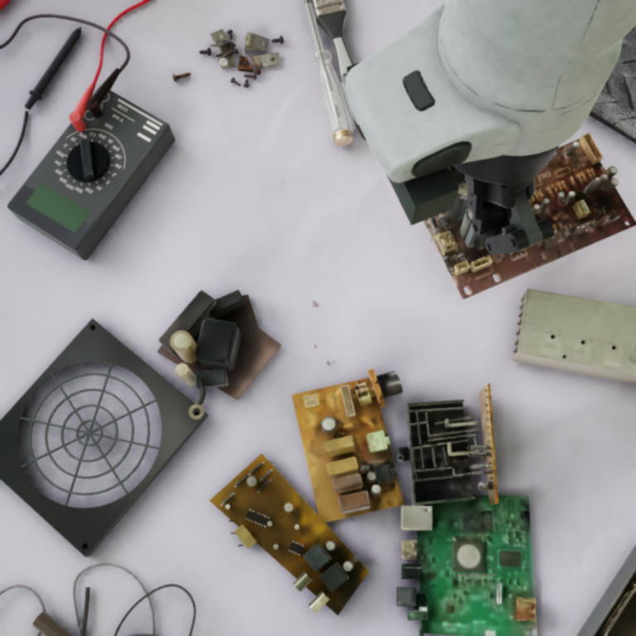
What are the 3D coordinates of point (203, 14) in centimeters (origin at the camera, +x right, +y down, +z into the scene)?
(-10.4, -27.5, 80.0)

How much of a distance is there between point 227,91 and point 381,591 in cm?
44.0

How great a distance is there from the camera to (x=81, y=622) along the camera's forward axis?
25.91 inches

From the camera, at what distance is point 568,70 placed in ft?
1.293

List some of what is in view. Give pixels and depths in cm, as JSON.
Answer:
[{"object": "black fan grille", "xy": [84, 522], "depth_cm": 66.8}, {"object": "orange circuit board", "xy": [349, 461], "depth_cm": 65.1}, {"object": "dark grey multimeter", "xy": [122, 144], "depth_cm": 73.4}, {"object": "heat sink", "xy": [592, 325], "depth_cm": 67.4}, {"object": "small board", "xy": [226, 330], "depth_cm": 68.0}]

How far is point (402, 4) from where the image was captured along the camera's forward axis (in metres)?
0.793

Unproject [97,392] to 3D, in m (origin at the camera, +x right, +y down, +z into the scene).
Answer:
(-0.177, 0.060, 0.706)

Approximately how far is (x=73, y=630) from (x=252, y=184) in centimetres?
38.1

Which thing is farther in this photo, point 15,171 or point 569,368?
point 15,171

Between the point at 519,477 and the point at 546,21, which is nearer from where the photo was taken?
the point at 546,21

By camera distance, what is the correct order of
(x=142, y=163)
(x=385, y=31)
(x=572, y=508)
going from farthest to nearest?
1. (x=385, y=31)
2. (x=142, y=163)
3. (x=572, y=508)

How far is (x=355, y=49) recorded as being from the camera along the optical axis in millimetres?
782

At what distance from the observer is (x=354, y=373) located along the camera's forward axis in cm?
70.1

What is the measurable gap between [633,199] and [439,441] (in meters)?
0.262

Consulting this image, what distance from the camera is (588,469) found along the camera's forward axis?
0.672 meters

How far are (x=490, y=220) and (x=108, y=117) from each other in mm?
346

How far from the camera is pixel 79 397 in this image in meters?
0.706

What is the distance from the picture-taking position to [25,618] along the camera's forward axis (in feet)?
2.168
